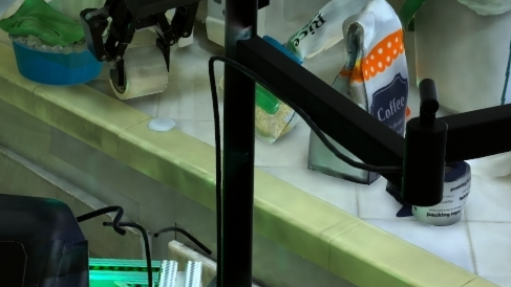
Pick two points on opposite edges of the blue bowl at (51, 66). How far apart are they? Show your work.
Physical size ≈ 9.9 cm
Opposite edges: (16, 61), (100, 72)
Size in pixels = √((100 - 16)² + (72 - 61)²) = 85 px
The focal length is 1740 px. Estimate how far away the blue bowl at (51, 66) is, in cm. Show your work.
Distance = focal length × physical size / size in pixels = 1740 × 9.9 / 85 = 202.7 cm
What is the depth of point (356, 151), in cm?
114.3
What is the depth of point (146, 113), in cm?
198.2
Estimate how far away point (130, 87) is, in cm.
198.2
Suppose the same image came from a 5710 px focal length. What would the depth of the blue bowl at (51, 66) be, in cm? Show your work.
Distance = focal length × physical size / size in pixels = 5710 × 9.9 / 85 = 665.0 cm
